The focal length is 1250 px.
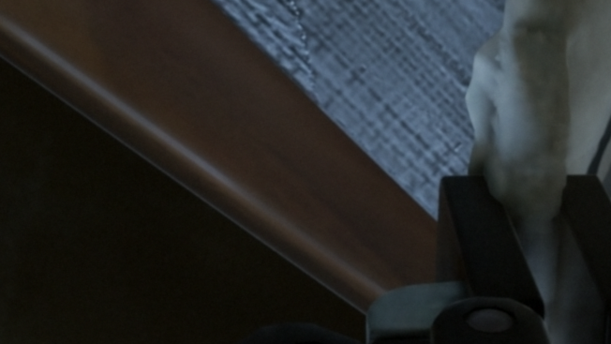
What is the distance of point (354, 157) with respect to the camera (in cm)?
22.6

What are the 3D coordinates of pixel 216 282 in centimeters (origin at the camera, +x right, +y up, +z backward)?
(-2.7, -3.4, -38.9)

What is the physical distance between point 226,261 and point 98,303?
0.249 ft

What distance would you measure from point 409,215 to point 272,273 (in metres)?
0.195

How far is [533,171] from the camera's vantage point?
0.509ft

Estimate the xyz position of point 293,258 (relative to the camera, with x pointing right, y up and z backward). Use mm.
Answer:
(-2, -16, -237)

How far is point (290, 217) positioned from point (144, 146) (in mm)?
30

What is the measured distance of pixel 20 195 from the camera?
1.145 feet

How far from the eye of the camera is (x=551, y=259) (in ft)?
0.516

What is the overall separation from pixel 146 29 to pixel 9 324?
113mm

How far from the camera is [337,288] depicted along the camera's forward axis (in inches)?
9.42

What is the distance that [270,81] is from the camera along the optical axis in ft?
0.722

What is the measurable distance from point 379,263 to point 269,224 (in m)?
0.022

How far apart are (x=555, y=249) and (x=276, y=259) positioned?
278mm

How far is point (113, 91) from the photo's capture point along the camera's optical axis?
221 millimetres

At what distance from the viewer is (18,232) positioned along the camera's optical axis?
1.095 feet

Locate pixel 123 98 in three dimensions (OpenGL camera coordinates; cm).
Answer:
(-3.2, 1.3, -22.2)

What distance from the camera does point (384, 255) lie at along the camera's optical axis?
0.234 metres
